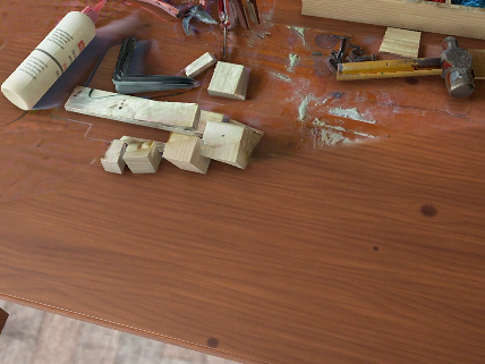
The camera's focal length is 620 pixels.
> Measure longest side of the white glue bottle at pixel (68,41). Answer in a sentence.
It's 19.0 cm long.
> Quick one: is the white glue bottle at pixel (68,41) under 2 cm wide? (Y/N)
N.
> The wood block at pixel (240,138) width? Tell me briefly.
Roughly 7.9 cm.
